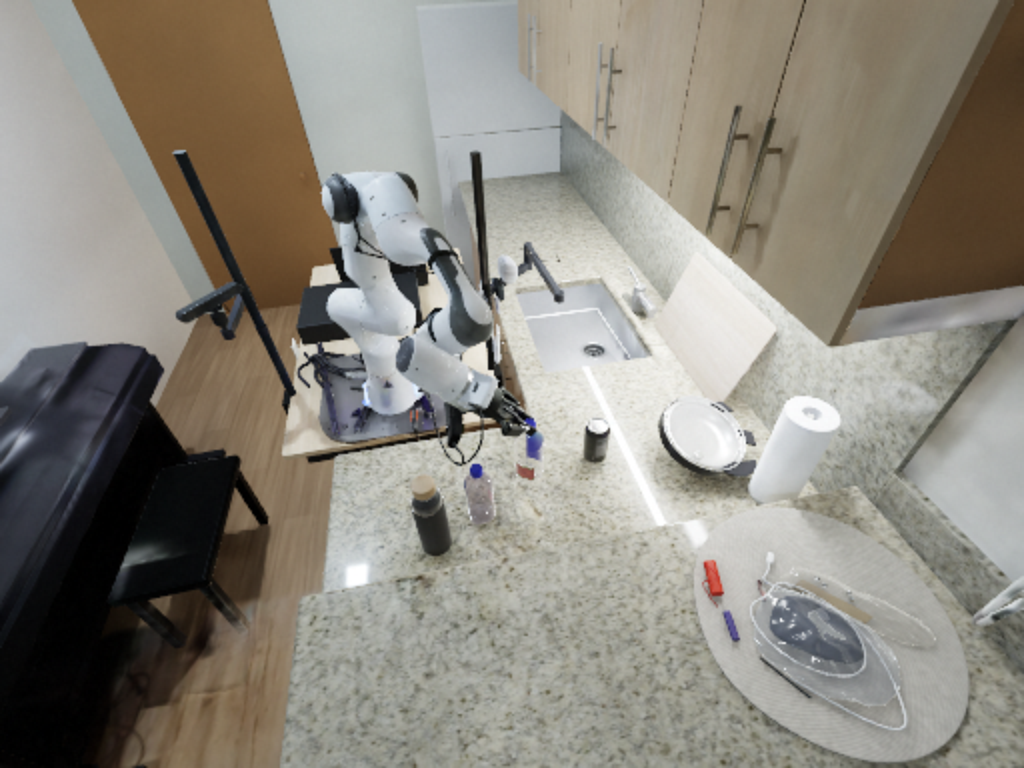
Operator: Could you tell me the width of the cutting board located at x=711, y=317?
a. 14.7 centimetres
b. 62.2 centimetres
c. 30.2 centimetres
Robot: c
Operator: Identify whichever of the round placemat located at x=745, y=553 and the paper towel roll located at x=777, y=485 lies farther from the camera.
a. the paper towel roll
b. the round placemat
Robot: a
